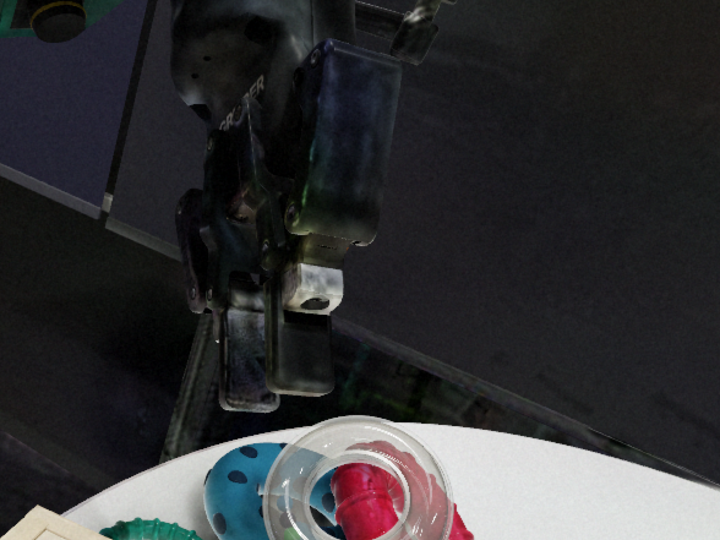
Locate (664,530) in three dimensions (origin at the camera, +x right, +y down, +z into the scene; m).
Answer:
(0.210, 0.183, 0.538)

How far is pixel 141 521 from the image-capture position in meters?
0.320

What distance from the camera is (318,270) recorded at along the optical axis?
9.12 inches

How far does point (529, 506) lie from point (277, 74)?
0.362 meters

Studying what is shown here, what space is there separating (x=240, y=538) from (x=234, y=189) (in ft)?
0.533

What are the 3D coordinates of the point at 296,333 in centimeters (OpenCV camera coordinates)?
(-2.1, 2.1, 23.4)

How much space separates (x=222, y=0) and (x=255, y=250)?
91 mm

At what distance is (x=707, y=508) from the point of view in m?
0.604

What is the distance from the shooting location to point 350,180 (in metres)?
0.225

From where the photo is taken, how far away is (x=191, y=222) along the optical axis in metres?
0.307

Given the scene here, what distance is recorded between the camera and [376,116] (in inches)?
8.97

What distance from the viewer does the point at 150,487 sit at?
1.198 feet

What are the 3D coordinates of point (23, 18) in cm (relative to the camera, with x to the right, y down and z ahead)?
(-13.7, -10.2, 28.6)

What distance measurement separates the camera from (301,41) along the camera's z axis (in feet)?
0.833

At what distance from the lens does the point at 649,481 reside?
616 millimetres
